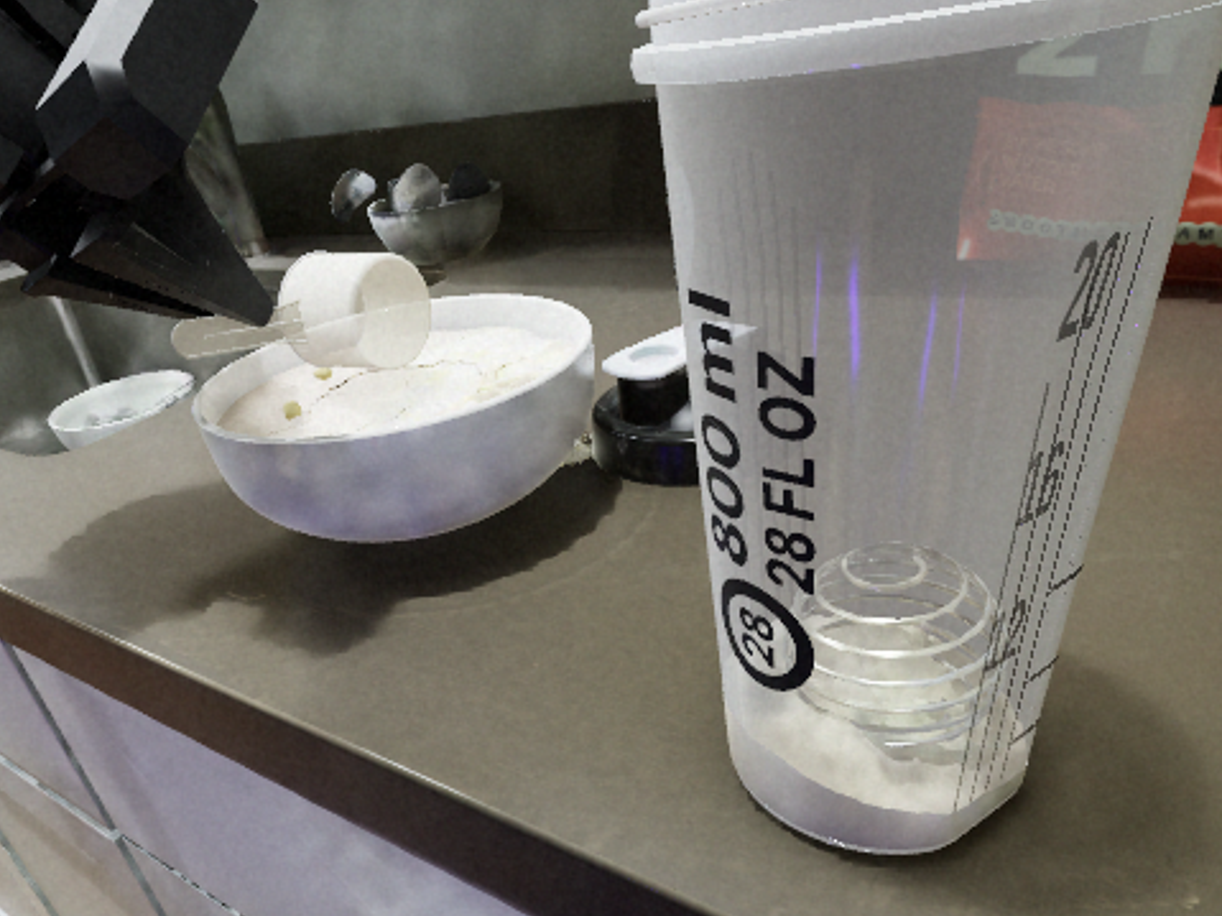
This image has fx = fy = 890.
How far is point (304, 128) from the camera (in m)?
1.01
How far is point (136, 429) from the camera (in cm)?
55.9
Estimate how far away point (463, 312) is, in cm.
43.2
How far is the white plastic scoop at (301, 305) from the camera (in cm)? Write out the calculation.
Real span ≈ 4.0 cm
Edge pixels: (301, 257), (301, 359)
Apparent span = 359 - 257 = 102 px
Distance from the camera = focal length * real span / apparent span = 890 * 4.0 / 102 = 34.9 cm
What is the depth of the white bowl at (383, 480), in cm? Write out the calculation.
Real span ≈ 14.5 cm
Edge pixels: (223, 477), (593, 371)
Apparent span = sqrt((593 - 223)^2 + (477 - 371)^2) = 385 px
Distance from the camera = focal length * real span / apparent span = 890 * 14.5 / 385 = 33.5 cm
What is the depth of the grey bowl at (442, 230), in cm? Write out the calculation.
Real span ≈ 10.9 cm
Edge pixels: (380, 235), (499, 217)
Apparent span = sqrt((499 - 380)^2 + (235 - 217)^2) = 120 px
Distance from the camera = focal length * real span / apparent span = 890 * 10.9 / 120 = 80.8 cm
